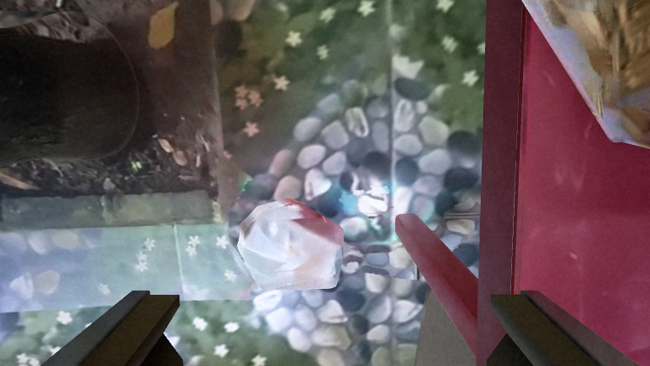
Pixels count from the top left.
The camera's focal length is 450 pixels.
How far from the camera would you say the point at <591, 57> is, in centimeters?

The photo places the point at <591, 57> at a depth of 19.1 centimetres.

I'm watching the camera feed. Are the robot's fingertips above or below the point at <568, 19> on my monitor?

In the camera image, the robot's fingertips are below the point at <568, 19>.

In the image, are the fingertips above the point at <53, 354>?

Yes.

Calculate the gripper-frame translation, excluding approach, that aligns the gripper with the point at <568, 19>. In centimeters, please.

You point straight at the point at <568, 19> after moving 10.0 centimetres to the right and 9.1 centimetres up.

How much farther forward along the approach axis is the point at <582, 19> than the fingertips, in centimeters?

The fingertips would draw even with the point at <582, 19> after a forward move of 8.3 centimetres.

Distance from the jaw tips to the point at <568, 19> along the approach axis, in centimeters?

The approach-axis offset between the TCP and the point at <568, 19> is 8.3 centimetres.

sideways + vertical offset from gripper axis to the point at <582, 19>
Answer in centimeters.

The in-plane displacement from the gripper axis to the point at <582, 19> amounts to 10.6 centimetres to the right and 9.1 centimetres up.

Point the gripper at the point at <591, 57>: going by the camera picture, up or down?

Seen from the hand camera, aiming at the point at <591, 57> calls for a shift up.

